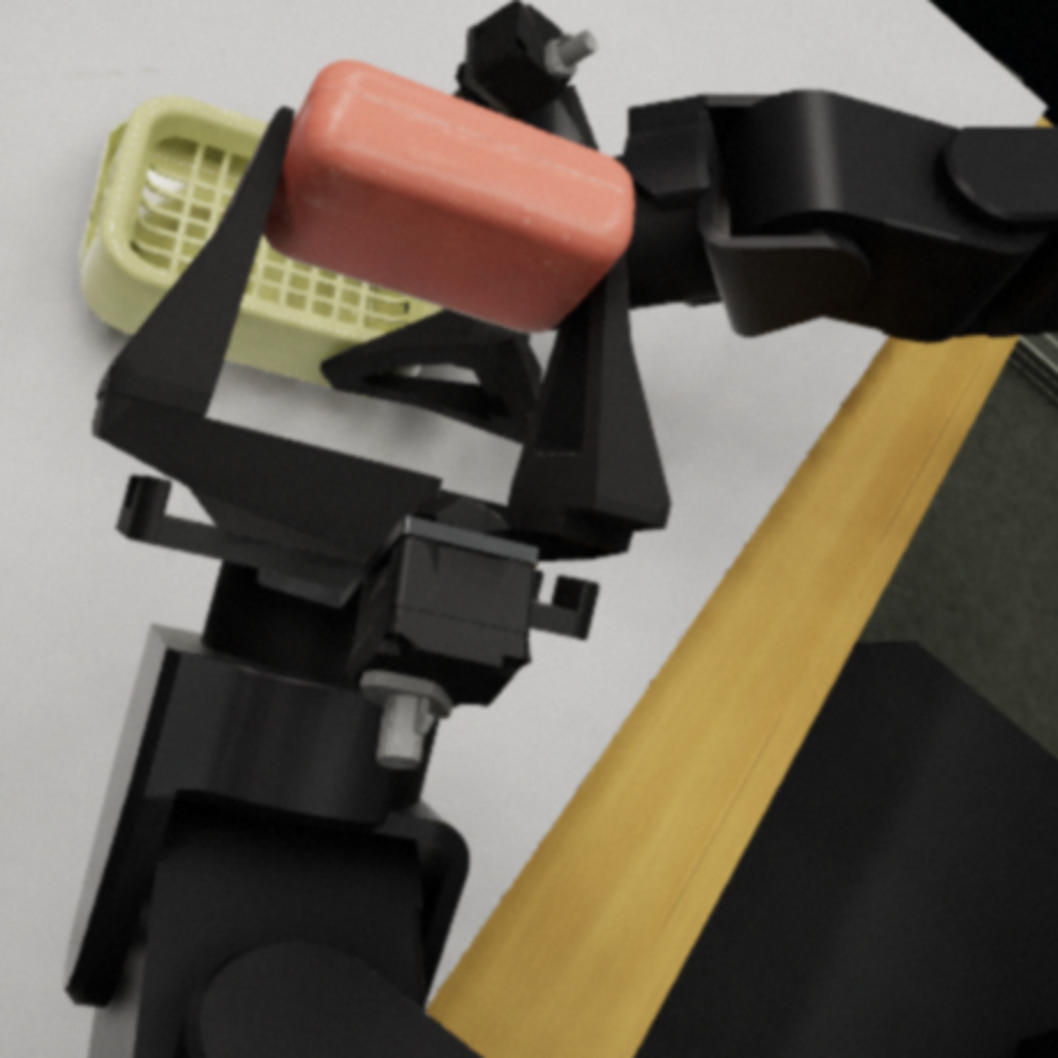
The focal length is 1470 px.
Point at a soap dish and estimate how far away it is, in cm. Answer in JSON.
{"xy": [179, 128], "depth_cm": 54.0}
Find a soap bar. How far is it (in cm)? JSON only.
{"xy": [449, 234], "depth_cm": 33.2}
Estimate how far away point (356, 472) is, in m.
0.310
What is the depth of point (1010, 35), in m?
2.019
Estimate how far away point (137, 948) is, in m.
0.294
